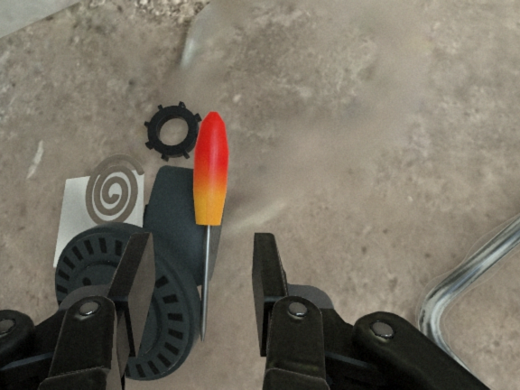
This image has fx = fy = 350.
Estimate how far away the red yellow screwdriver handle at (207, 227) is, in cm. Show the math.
Physical span ≈ 15.5 cm
Edge pixels: (203, 341), (213, 112)
Span in the image = √((213 - 203)² + (341 - 112)²) = 229 px
Depth = focal length · physical span / span in the image = 350 · 15.5 / 229 = 23.7 cm
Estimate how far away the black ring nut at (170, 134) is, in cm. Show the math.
Physical span ≈ 4.6 cm
Edge pixels: (158, 152), (188, 109)
Span in the image = √((188 - 158)² + (152 - 109)²) = 52 px
Depth = focal length · physical span / span in the image = 350 · 4.6 / 52 = 31.0 cm
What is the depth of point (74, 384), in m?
0.062
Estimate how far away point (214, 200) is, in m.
0.234
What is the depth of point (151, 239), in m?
0.126
